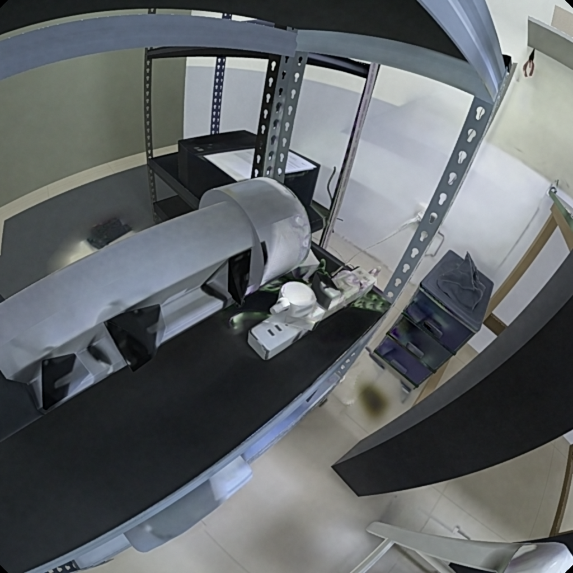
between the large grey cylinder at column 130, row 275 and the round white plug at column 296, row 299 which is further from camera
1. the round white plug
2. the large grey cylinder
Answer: 1
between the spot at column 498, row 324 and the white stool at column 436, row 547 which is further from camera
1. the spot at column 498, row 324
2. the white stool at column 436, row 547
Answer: 1
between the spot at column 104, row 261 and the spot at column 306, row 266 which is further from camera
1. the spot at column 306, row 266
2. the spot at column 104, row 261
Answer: 1
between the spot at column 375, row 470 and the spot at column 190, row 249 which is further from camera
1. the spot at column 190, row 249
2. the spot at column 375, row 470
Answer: 2
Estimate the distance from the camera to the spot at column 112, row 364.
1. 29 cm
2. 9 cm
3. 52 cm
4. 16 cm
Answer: 1
